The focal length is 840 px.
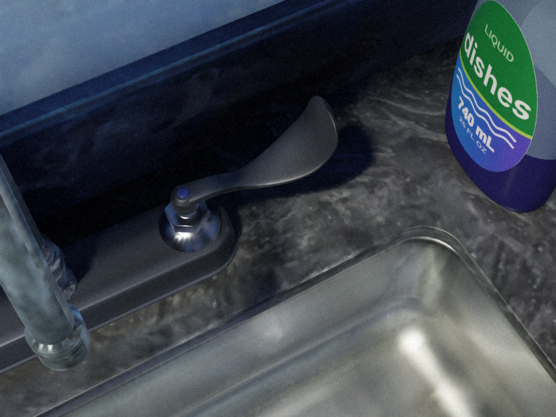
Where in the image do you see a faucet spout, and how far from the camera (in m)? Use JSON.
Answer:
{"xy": [62, 338], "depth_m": 0.322}

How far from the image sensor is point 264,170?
556mm

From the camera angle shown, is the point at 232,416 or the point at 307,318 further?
the point at 232,416

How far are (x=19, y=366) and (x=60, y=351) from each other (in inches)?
9.65

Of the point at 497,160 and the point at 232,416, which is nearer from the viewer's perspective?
the point at 497,160

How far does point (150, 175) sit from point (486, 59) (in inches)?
10.12

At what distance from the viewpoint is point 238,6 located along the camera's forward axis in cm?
56.9

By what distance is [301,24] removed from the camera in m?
0.587

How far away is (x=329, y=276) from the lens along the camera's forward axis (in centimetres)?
59.2

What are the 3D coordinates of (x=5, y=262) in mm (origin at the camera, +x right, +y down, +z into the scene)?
(-94, 19, 289)

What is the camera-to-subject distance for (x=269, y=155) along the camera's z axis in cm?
56.1

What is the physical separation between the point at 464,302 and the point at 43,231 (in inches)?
12.29

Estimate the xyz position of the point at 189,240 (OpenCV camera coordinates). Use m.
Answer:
(-0.059, 0.021, 0.560)

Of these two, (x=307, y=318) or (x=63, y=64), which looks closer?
(x=63, y=64)

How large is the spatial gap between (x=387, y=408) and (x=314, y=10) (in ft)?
1.046

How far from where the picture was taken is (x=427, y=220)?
0.604 meters

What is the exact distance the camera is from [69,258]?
0.563 metres

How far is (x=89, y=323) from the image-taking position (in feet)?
1.823
